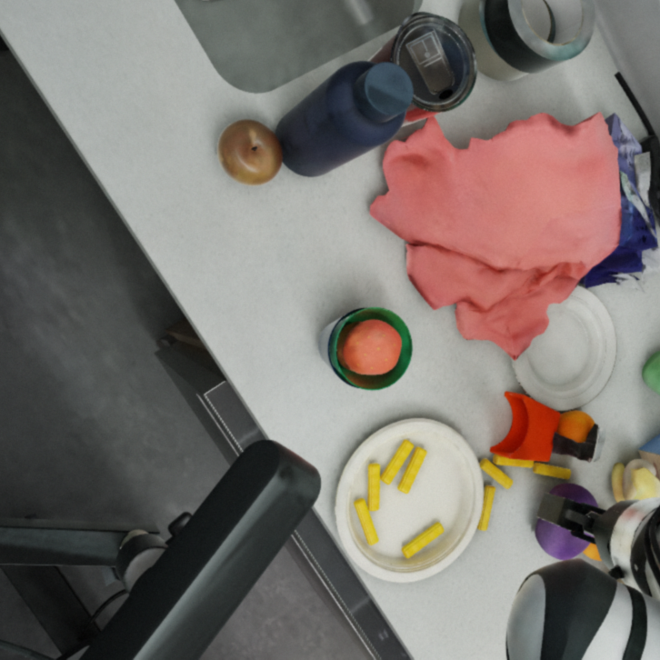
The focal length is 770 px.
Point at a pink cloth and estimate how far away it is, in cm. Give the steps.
Position in the image: (479, 232)
Endpoints: (493, 136), (499, 346)
Size in the image = √((499 − 493)² + (346 − 136)²) = 210 px
True size ≈ 23.7 cm
Distance = focal length × true size / size in the image = 770 × 23.7 / 210 = 86.9 cm
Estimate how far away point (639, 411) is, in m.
1.008
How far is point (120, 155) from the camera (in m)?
0.730
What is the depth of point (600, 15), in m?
0.972
